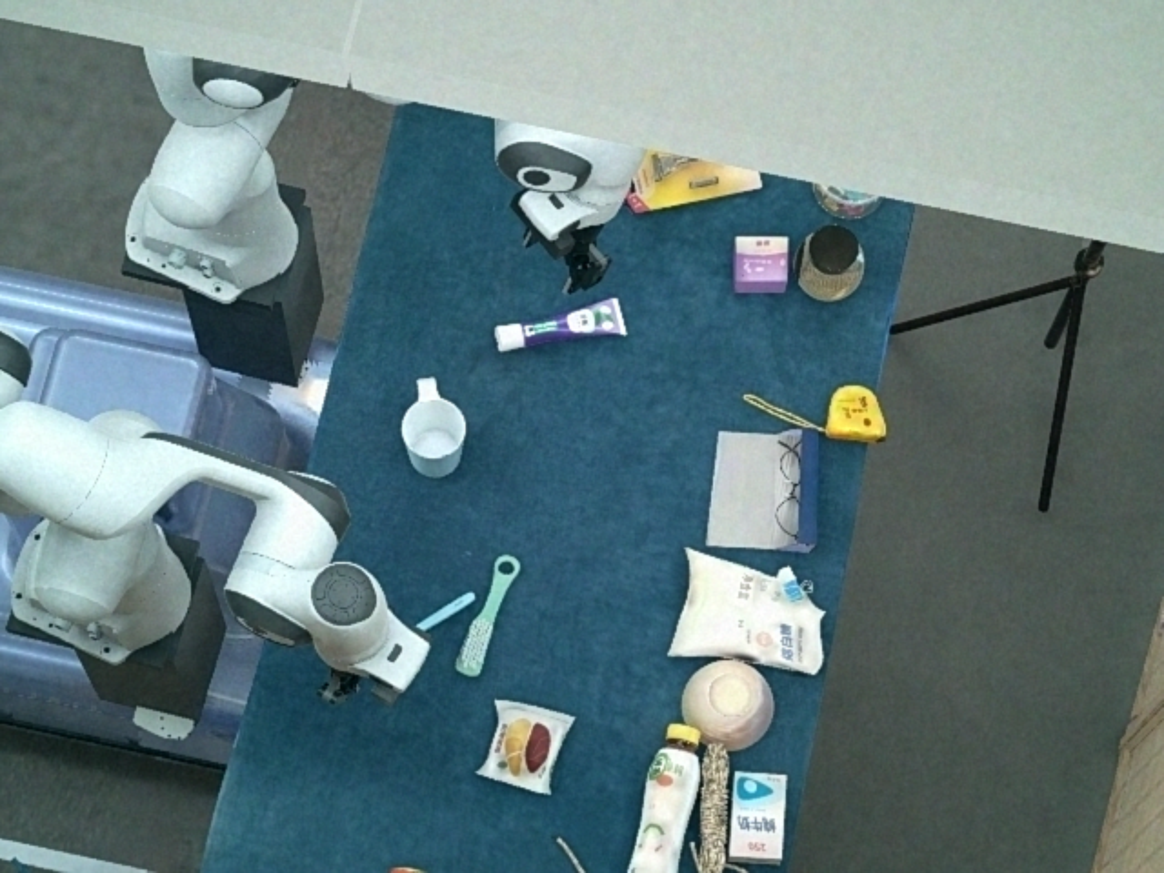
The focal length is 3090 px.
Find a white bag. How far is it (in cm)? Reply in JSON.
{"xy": [713, 613], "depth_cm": 387.9}
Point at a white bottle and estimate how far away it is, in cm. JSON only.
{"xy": [679, 782], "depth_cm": 378.5}
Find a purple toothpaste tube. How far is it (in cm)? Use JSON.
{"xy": [606, 319], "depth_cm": 402.8}
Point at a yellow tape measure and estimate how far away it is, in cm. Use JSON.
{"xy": [861, 424], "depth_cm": 396.9}
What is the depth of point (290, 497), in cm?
338.4
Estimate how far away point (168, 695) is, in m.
4.081
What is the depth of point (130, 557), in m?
3.548
